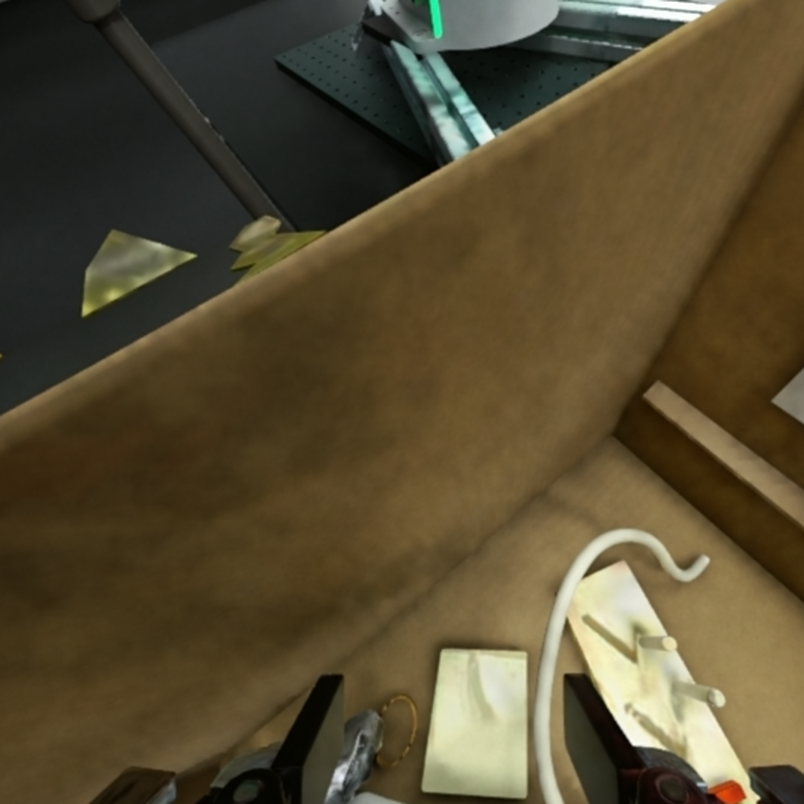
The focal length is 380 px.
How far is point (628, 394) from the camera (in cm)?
25.5
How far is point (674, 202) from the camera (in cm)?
11.4
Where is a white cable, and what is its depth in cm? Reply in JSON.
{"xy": [544, 693], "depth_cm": 15.3}
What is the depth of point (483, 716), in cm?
22.5
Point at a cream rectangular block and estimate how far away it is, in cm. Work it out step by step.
Location: (478, 762)
Endpoints: (431, 720), (527, 725)
Span in pixels = √((527 - 431)² + (725 - 720)²) = 96 px
Physical span ≈ 5.6 cm
Depth = focal length · physical span / span in pixels = 380 · 5.6 / 96 = 22.2 cm
